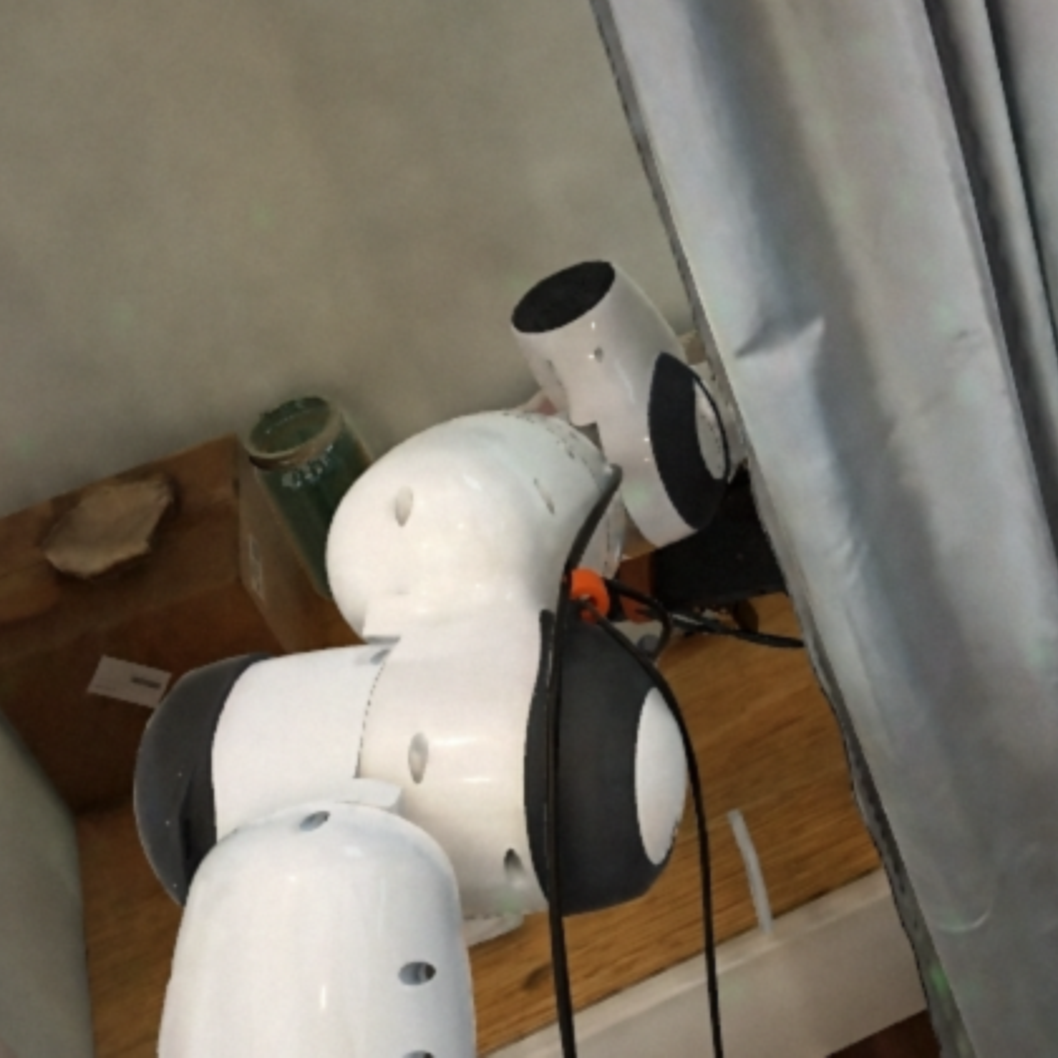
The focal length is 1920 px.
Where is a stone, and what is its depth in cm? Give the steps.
Location: (117, 520)
Edges: (48, 559), (173, 501)
Size in the image = sqrt((173 - 48)**2 + (559 - 501)**2) = 138 px
Physical size ~ 10.6 cm
Depth = focal length * physical size / size in the image = 1920 * 10.6 / 138 = 147.5 cm
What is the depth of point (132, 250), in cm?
155.4
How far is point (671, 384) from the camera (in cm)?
112.2
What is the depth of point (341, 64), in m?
1.529
